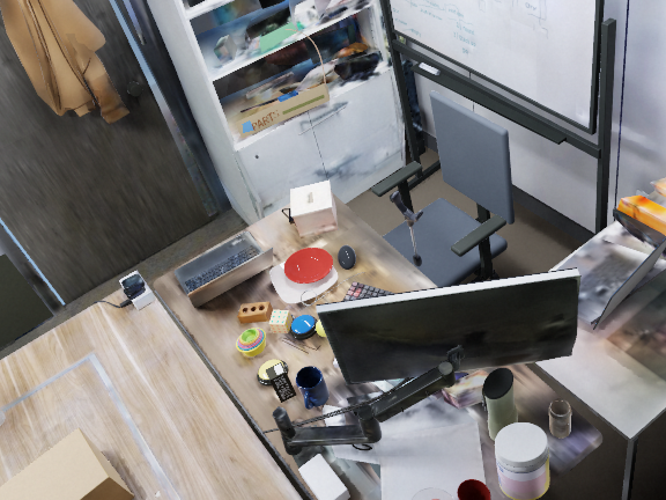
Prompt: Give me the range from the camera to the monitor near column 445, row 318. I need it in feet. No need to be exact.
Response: 6 ft.

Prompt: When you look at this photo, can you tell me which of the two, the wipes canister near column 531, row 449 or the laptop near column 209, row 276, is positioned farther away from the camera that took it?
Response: The laptop.

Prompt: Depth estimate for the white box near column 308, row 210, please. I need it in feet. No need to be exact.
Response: 8 ft.

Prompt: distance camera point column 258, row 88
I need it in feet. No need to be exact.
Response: 11 ft.

